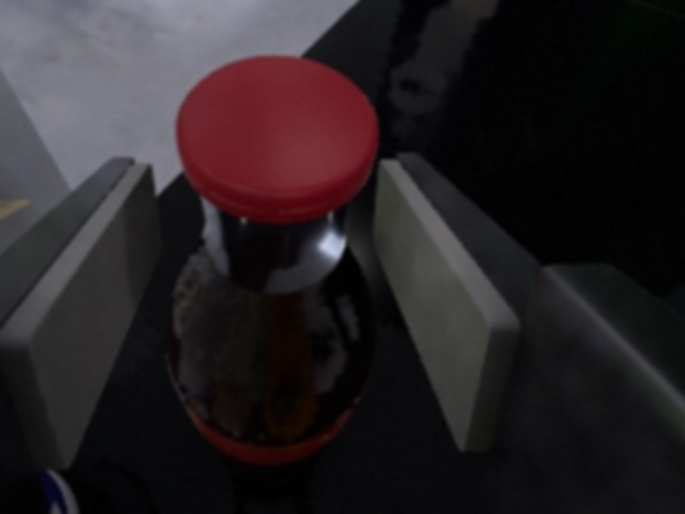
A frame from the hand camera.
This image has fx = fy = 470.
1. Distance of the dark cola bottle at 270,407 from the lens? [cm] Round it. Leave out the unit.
10
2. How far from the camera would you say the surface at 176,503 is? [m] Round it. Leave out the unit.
0.21
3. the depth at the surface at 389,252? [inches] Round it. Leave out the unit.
3
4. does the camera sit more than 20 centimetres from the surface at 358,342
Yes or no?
no
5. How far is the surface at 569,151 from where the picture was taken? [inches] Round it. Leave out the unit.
14
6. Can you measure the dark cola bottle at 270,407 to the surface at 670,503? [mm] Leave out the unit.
79
